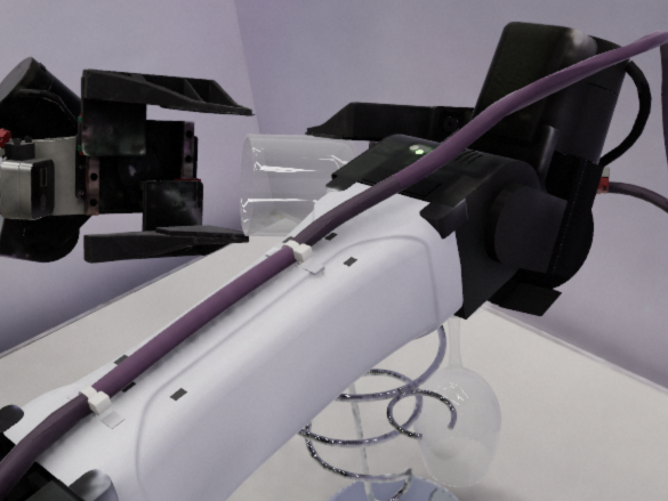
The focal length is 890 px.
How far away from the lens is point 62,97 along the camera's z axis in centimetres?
71.4

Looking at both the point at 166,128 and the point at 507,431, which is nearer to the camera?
the point at 166,128

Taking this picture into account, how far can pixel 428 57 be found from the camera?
1.022 metres

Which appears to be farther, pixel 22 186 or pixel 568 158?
pixel 22 186

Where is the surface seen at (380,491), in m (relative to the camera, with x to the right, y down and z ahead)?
(0.044, 0.226, 0.840)

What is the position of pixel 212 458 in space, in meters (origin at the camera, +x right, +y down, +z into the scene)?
(-0.041, 0.069, 0.297)

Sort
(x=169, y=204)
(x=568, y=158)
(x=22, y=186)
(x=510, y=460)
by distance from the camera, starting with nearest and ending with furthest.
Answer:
1. (x=568, y=158)
2. (x=22, y=186)
3. (x=169, y=204)
4. (x=510, y=460)

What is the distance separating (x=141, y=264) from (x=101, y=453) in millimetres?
1080

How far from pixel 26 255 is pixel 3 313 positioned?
51.0 centimetres

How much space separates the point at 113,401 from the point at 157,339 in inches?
0.98

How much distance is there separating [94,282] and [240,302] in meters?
1.012

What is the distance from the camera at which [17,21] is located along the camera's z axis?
3.603ft

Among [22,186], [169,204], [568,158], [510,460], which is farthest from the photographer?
[510,460]

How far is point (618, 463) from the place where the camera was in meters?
0.863

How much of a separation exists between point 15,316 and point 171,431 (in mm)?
1021

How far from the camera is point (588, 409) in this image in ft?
3.065

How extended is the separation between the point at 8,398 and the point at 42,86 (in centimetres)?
51.4

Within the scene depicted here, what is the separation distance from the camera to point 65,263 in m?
1.246

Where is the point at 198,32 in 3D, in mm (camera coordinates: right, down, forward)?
(-197, -315, 1267)

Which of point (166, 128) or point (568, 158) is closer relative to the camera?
point (568, 158)

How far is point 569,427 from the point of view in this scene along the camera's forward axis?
91.4cm

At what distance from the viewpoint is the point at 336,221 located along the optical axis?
1.131ft

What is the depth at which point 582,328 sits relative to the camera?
1.017 m
